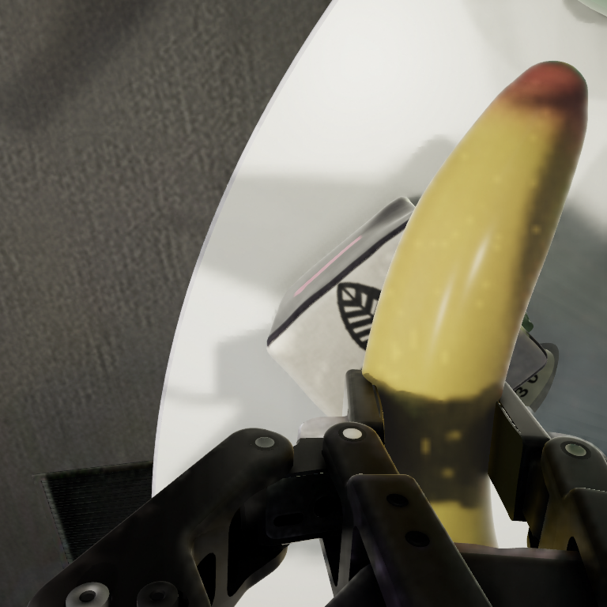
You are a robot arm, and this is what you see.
The yellow banana at (x=424, y=382) appears at a camera distance of 5.5 inches.
Relative to the camera, the spot at (x=30, y=464) sits at a depth of 46.7 inches.
In this image, the depth of the spot at (x=396, y=160) is roughly 10.4 inches.
